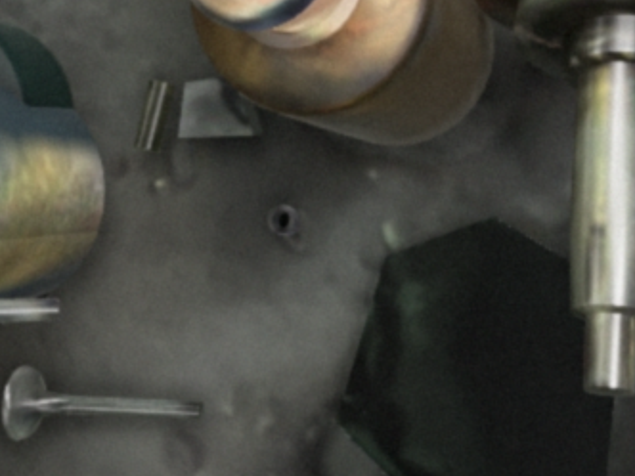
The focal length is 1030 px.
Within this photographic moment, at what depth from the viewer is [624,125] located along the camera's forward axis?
228 millimetres

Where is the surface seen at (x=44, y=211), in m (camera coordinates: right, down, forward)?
(-0.077, -0.008, 0.298)

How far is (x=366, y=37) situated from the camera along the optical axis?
0.701ft

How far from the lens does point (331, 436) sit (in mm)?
301

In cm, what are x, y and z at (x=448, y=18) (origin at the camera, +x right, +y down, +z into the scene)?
(3.0, -5.0, 23.1)

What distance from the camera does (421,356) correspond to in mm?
294

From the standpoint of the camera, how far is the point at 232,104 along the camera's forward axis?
0.313 meters

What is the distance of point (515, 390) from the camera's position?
0.924 feet

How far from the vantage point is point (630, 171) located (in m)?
0.224

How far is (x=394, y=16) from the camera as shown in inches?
8.38

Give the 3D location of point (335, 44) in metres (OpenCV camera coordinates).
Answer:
(0.004, -0.041, 0.215)

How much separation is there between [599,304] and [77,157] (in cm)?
16.7

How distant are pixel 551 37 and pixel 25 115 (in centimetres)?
15.2

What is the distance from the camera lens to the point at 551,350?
27.9 centimetres
